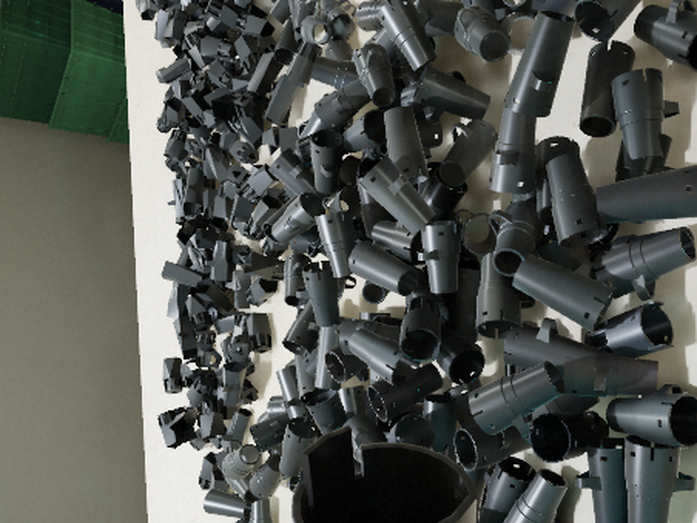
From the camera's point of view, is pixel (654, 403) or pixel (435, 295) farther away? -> pixel (435, 295)
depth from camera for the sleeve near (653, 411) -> 314 mm
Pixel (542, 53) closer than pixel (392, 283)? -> yes
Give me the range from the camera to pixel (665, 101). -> 353 mm
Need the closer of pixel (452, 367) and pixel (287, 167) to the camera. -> pixel (452, 367)
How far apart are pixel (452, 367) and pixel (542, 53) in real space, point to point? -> 192 mm
